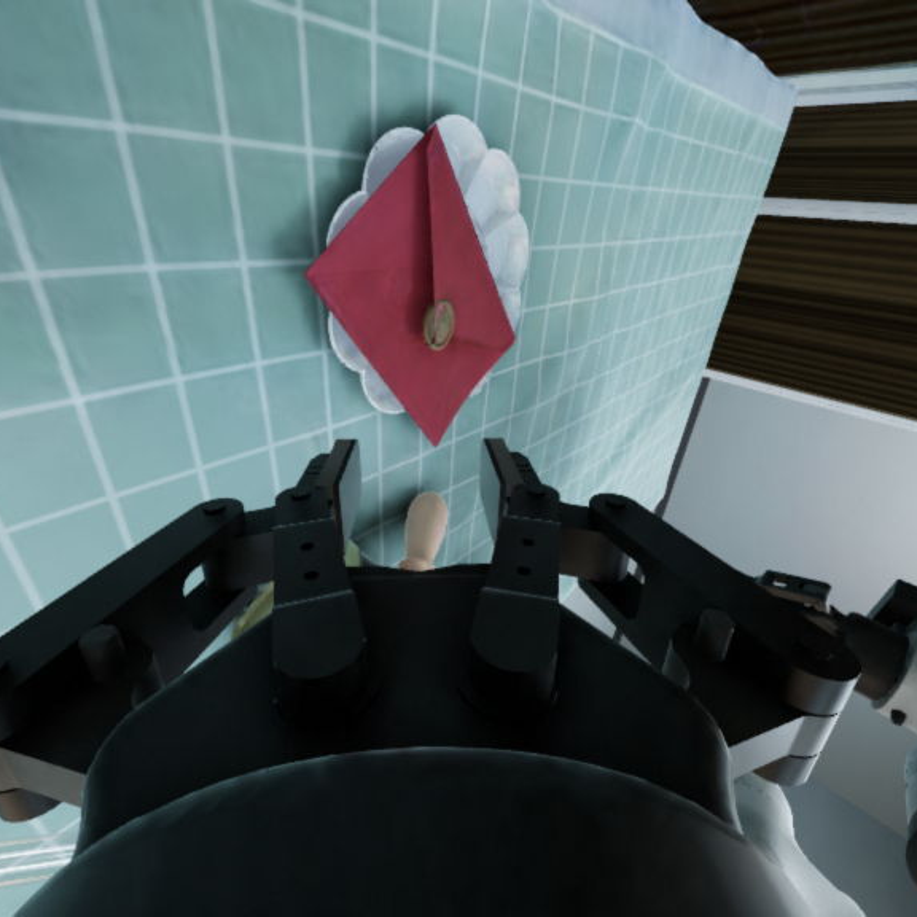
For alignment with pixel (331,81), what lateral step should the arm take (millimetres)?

38 mm to the left.

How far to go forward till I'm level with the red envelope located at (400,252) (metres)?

0.144 m.

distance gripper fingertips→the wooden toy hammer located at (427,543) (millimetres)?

195 mm.

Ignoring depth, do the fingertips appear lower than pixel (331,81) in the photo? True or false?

True.

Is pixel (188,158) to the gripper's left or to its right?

Left.

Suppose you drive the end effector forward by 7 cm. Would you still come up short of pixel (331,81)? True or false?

True.

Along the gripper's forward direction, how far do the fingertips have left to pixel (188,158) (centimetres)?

8.5 cm.

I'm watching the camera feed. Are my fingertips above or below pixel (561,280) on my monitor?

Below.

